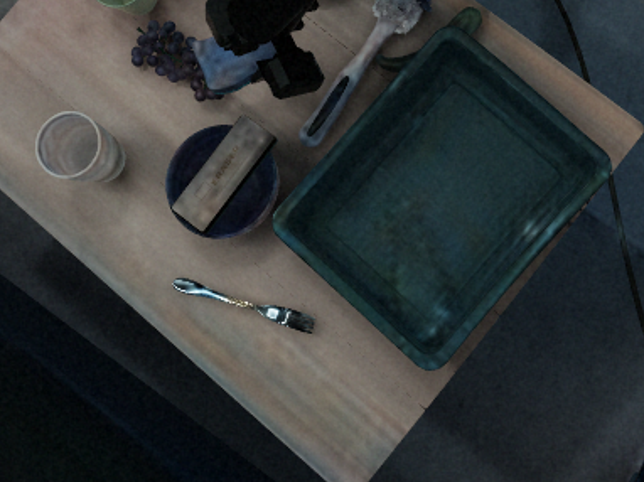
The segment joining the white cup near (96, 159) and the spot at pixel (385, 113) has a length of 0.36 m.
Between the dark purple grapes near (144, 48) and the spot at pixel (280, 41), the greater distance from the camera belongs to the dark purple grapes near (144, 48).
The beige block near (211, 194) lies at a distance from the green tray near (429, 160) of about 0.28 m.
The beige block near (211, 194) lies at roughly 1.22 m from the camera.
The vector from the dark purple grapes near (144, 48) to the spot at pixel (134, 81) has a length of 0.06 m.
